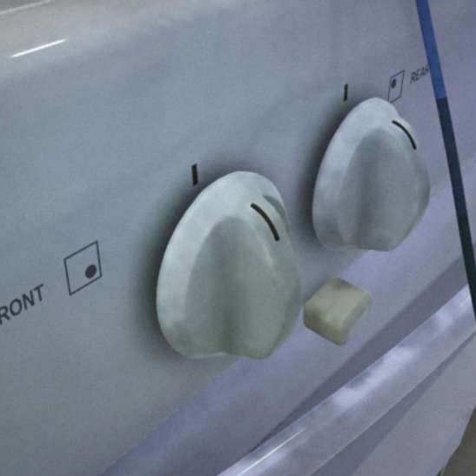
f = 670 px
What is the longest dimension of the stove knob at (355, 209)?
0.055 metres.
How wide does the stove knob at (355, 209) measure?
0.038 metres.
what is distance of the stove knob at (355, 209) to the camera
0.235 metres.
